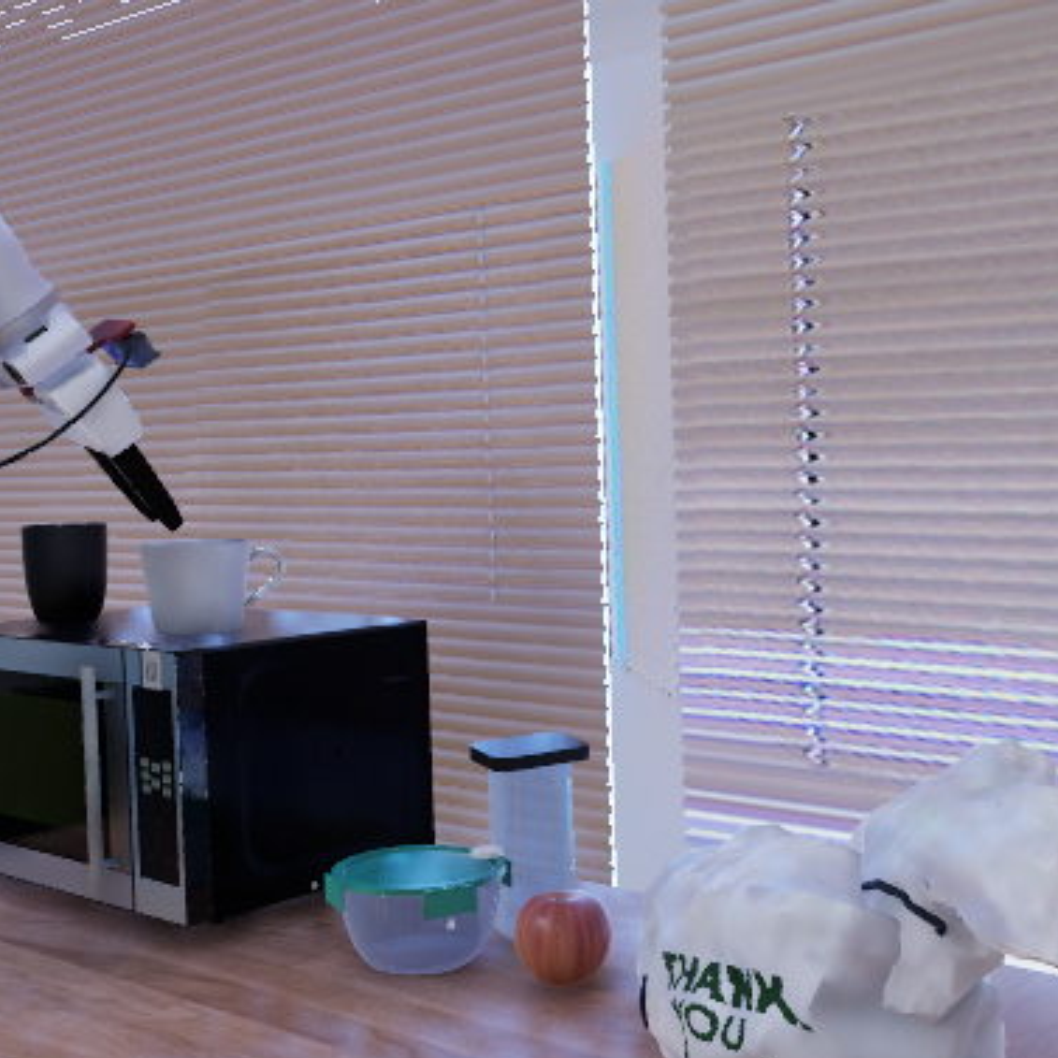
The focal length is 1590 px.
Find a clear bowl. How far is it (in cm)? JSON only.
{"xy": [369, 924], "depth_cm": 126.0}
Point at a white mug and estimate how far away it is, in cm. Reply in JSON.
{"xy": [214, 604], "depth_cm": 147.2}
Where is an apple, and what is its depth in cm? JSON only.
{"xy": [559, 941], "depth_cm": 120.9}
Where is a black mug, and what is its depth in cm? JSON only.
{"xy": [60, 585], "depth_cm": 160.9}
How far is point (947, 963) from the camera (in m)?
0.90
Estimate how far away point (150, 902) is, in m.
1.40
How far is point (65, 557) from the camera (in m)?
1.61
